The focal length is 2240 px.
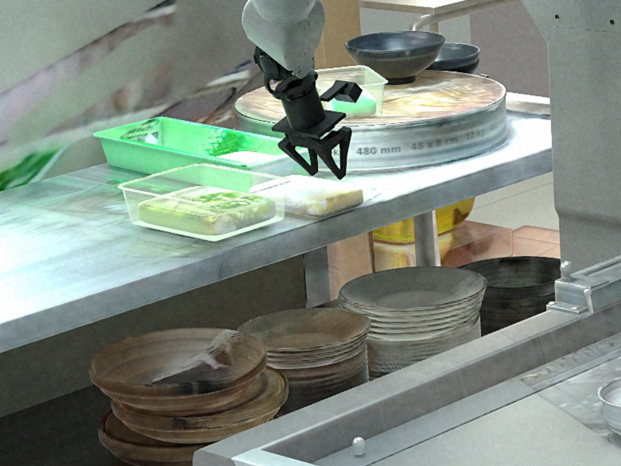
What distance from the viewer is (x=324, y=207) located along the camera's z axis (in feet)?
11.278

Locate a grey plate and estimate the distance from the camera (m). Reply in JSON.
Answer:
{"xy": [370, 289], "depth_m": 3.878}

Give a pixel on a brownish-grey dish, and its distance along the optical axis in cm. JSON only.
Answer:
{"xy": [302, 333], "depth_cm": 374.9}

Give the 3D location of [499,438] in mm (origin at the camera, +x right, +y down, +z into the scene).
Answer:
(222, 241, 2631)

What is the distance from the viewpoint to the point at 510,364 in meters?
2.838

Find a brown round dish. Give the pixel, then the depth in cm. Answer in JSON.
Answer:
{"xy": [155, 383], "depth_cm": 352.1}

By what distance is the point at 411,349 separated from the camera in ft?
12.256

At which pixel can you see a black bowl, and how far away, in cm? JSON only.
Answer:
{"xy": [408, 56], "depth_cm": 391.5}

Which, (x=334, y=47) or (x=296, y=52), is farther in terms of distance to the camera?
(x=334, y=47)

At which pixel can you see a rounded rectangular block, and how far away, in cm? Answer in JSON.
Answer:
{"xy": [323, 200], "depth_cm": 343.7}

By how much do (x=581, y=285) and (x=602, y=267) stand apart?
85mm

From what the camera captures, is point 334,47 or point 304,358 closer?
point 304,358

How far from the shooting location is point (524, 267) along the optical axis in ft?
13.546

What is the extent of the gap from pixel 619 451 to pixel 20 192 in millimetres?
1476

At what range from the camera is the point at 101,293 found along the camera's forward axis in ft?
10.324

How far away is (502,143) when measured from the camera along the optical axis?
3.832m

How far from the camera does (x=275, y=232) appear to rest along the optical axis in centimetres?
338.2

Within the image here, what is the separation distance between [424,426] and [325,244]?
796 millimetres

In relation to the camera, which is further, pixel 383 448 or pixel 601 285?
pixel 601 285

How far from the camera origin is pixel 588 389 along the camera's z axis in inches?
109.29

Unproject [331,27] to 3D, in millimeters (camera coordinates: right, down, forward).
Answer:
(52, -496, 5414)

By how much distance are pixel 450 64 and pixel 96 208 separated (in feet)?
2.741
